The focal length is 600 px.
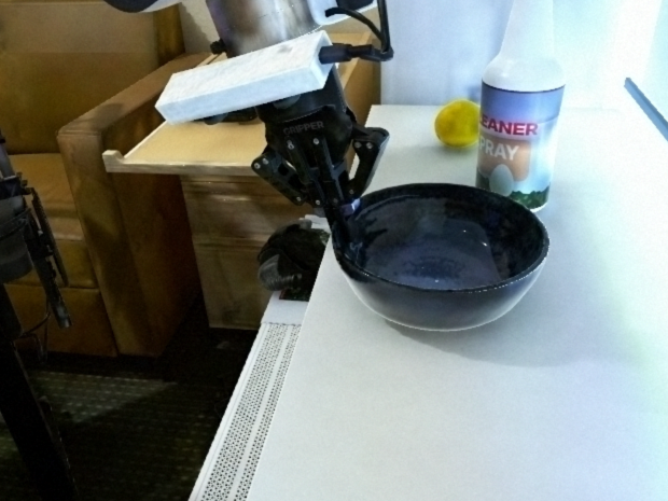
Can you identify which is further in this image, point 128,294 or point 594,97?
point 128,294

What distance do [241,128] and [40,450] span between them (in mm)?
724

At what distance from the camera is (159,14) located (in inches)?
65.40

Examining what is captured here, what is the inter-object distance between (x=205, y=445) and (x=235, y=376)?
8.39 inches

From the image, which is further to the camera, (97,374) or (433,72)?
(97,374)

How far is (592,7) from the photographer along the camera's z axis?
886 millimetres

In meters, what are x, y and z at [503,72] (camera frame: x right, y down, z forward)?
(0.171, -0.179, 0.604)

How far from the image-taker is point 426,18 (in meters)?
0.932

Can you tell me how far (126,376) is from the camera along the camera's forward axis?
5.280 feet

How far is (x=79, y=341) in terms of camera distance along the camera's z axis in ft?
4.979

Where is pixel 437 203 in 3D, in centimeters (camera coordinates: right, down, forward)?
(10.4, -4.8, 60.1)

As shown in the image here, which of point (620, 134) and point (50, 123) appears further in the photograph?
point (50, 123)

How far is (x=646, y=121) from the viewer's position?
0.898 m

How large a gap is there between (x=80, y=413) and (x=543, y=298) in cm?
131.9

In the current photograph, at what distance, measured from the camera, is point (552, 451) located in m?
0.400

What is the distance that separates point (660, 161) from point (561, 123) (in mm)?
171

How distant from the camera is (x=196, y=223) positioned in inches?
57.18
